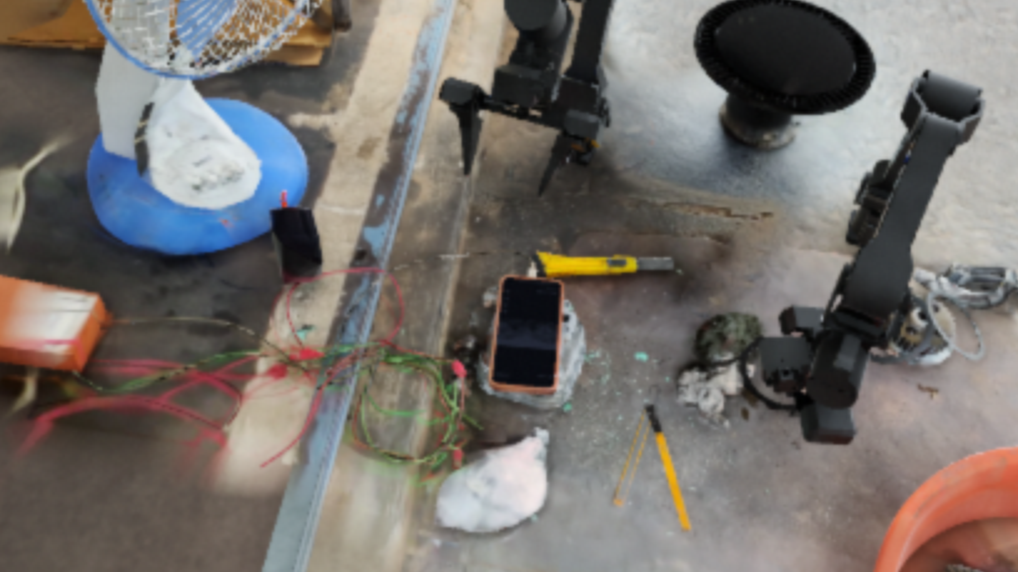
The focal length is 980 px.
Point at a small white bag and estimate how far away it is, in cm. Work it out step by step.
Position in the image: (480, 488)
Edges: (436, 524), (546, 464)
Apparent span = sqrt((546 - 436)^2 + (524 - 464)^2) = 125 px
Physical span: about 15.0 cm
Distance = focal length * physical span / apparent span = 980 * 15.0 / 125 = 117.6 cm
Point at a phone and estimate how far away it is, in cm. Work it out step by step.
Position in the image: (530, 320)
Edges: (494, 332), (560, 337)
Apparent span = sqrt((560 - 494)^2 + (337 - 332)^2) = 66 px
Physical span: about 8.1 cm
Distance = focal length * physical span / apparent span = 980 * 8.1 / 66 = 120.3 cm
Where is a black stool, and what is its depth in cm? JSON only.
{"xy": [789, 76], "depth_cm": 147.9}
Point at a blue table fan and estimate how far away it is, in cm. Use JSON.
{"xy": [150, 141], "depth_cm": 123.4}
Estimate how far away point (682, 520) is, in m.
1.173
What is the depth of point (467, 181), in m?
1.436
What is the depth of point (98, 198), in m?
1.246
